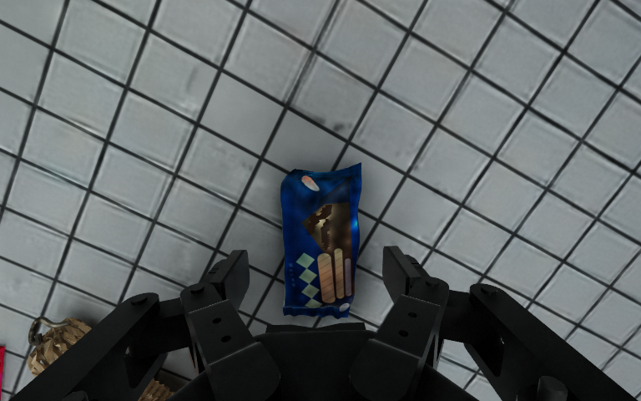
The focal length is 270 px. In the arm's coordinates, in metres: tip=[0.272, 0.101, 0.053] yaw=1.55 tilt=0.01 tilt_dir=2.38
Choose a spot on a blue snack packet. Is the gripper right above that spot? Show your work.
Blue snack packet: pixel (326, 215)
Where the gripper would land: (315, 246)
Offset right in the image ~ 0.007 m
Offset up in the image ~ 0.020 m
Image right, in the arm's axes = (cos(yaw), sin(yaw)) = (cos(1.55), sin(1.55)) = (0.021, 1.000)
Image up, in the arm's axes = (-sin(yaw), cos(yaw)) = (-1.000, 0.021)
Move = offset right * image right + offset up * image up = 0.007 * (0.021, 1.000) + 0.020 * (-1.000, 0.021) = (-0.020, 0.007) m
Target = tip + move = (0.272, 0.101) + (-0.020, 0.007) = (0.252, 0.108) m
Length of the move = sqrt((-0.020)**2 + 0.007**2) = 0.021 m
Lined up (within 0.02 m)? 0.021 >= 0.02, so no
